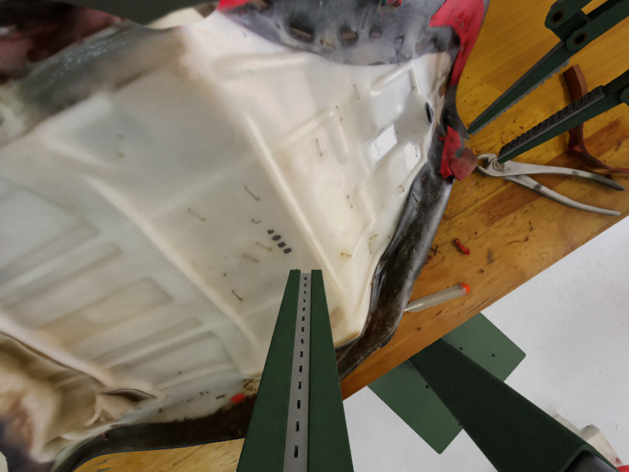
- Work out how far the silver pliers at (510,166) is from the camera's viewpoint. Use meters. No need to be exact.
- 0.27 meters.
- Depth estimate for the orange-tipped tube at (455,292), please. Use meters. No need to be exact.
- 0.26 meters.
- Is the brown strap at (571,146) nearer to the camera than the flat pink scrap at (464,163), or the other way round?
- The flat pink scrap.
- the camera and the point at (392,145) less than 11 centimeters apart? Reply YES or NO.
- NO.
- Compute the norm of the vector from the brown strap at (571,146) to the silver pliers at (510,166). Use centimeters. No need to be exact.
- 8 centimeters.
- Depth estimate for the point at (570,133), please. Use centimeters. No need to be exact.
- 27 centimeters.
